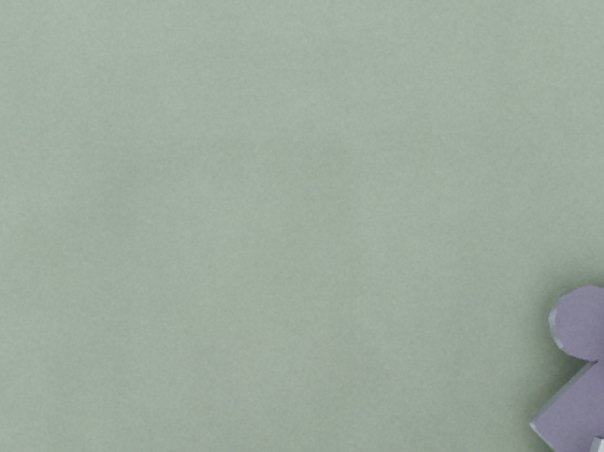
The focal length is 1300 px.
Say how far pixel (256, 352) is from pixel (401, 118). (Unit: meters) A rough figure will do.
~0.02 meters
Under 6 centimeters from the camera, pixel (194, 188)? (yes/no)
no
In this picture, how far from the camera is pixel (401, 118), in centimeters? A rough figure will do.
~11 centimeters
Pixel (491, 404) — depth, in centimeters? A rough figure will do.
~11 centimeters
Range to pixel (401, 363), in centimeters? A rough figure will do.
~11 centimeters
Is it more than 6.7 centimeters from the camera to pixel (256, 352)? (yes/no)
yes
